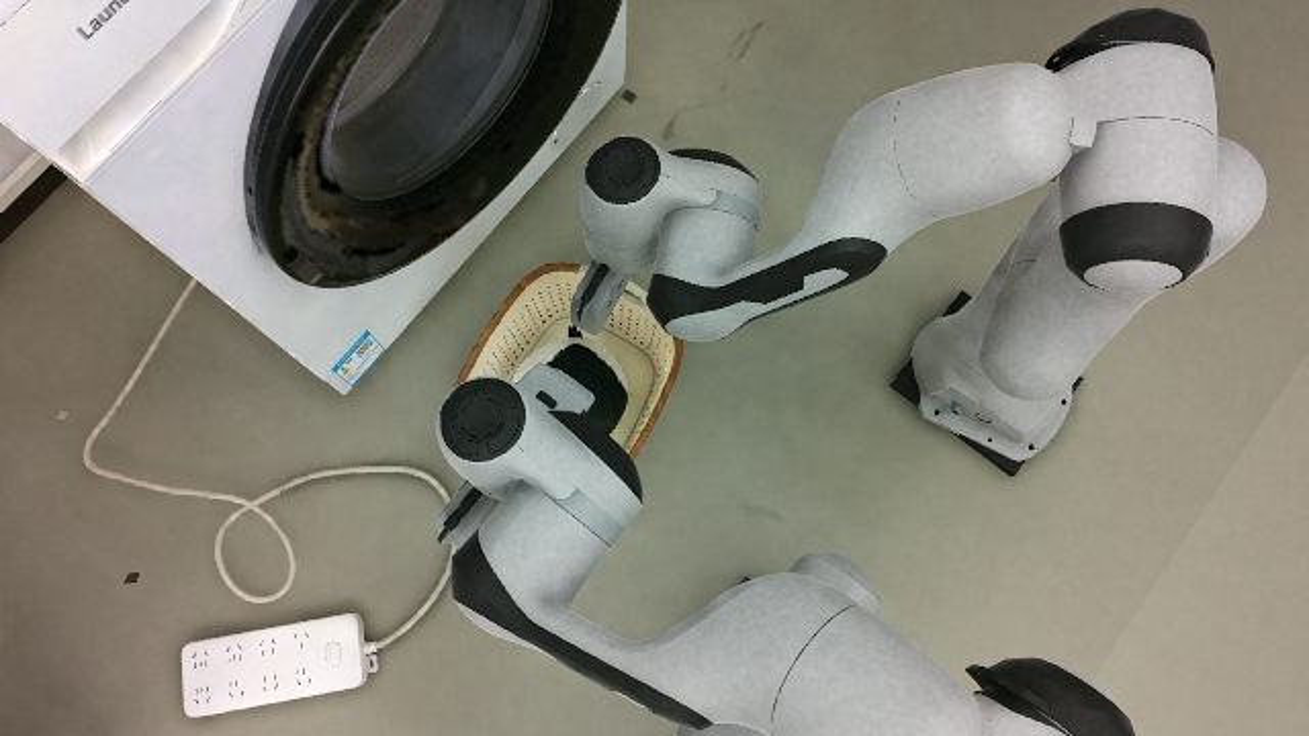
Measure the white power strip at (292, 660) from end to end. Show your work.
Actual size: about 23.9 cm
Edges: (182, 682), (375, 645)
Size in pixels = sqrt((375 - 182)^2 + (682 - 645)^2) = 197 px
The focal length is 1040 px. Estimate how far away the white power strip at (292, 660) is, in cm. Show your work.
Distance from the camera = focal length * actual size / size in pixels = 1040 * 23.9 / 197 = 126.2 cm
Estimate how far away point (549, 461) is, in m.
0.815
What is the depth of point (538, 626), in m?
0.785
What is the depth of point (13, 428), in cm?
139.5
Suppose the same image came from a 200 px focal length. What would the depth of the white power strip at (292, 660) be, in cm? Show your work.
Distance from the camera = focal length * actual size / size in pixels = 200 * 23.9 / 197 = 24.3 cm
